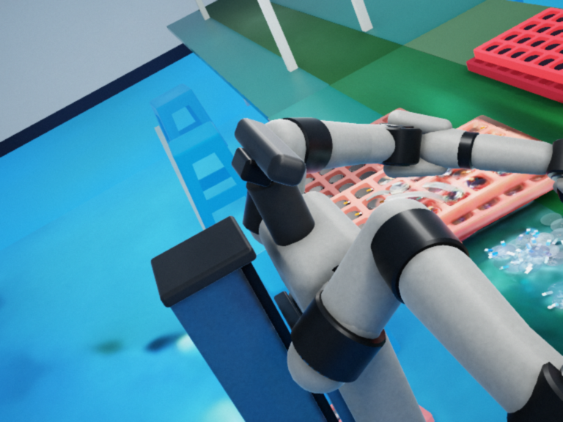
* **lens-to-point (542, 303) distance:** 1.210 m.
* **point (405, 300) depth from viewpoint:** 0.645 m.
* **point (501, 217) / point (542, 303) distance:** 0.300 m.
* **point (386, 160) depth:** 1.111 m.
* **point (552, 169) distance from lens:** 1.011 m.
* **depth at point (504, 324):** 0.562 m.
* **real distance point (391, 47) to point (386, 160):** 1.680 m.
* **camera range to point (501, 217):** 1.466 m.
